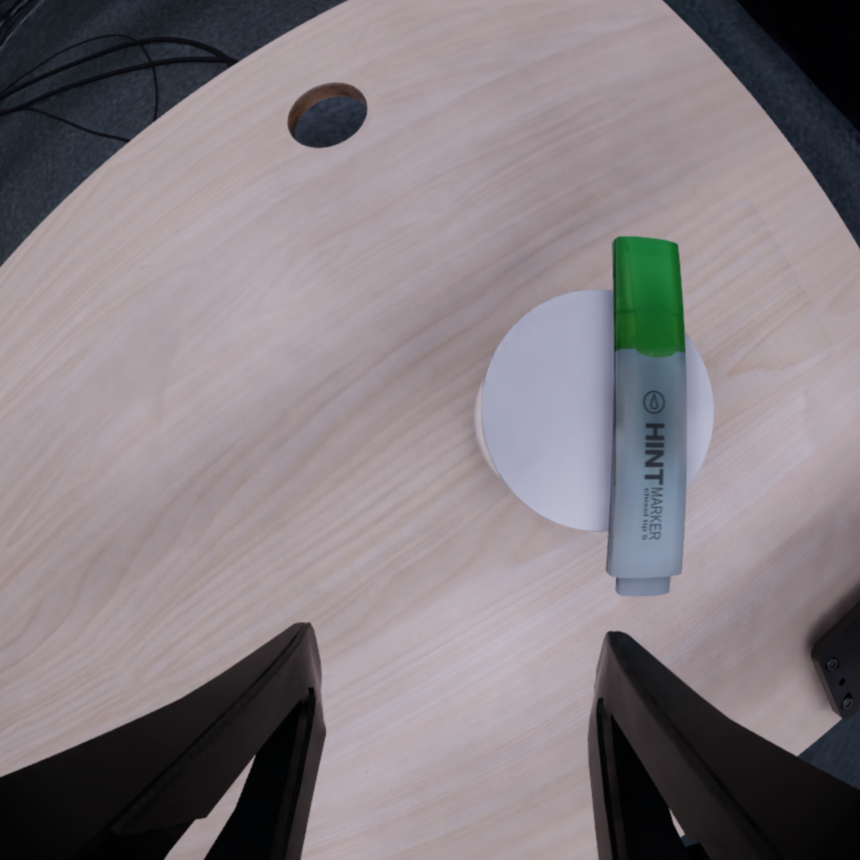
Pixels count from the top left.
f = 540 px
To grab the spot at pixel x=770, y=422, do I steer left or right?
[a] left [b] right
b
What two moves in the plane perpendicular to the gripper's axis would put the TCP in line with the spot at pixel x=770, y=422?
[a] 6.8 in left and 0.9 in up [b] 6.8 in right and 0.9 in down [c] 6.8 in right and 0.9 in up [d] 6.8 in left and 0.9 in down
b
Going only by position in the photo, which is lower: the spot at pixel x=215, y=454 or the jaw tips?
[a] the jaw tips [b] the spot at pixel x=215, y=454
a
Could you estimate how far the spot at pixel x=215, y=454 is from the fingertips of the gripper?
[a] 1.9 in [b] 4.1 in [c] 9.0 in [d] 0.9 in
c
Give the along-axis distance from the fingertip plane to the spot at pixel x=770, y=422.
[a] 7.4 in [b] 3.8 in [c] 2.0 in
a
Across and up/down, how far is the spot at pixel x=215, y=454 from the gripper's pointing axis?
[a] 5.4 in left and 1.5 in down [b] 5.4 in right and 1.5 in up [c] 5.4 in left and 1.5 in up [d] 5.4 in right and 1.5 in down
a
